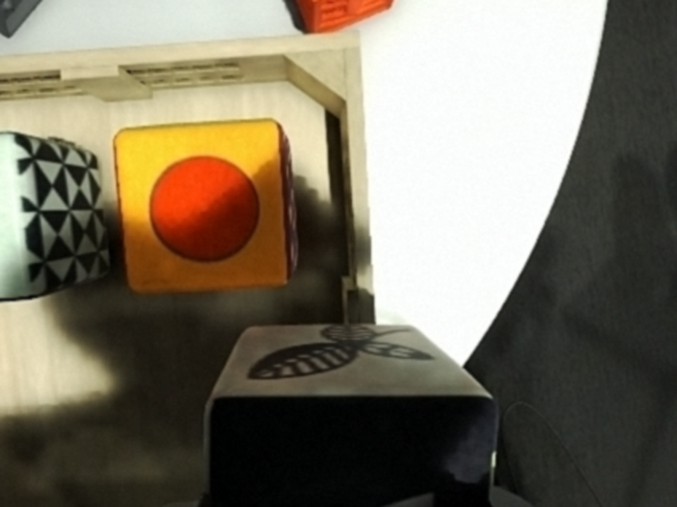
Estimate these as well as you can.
The front-to-back separation from the patterned block @ 234,220 back to the spot at 481,165 is 89 millimetres.
The front-to-back separation from the spot at 225,260 back to the spot at 123,429 is 85 millimetres.
The front-to-back separation from the spot at 190,131 back to the spot at 386,287 is 98 millimetres.
Along the camera's viewing axis, the spot at 10,102 is 259 millimetres out.
From where the picture was taken, the spot at 182,354 is about 282 millimetres away.
The distance of the spot at 190,131 from the patterned block @ 234,220 is about 45 millimetres.
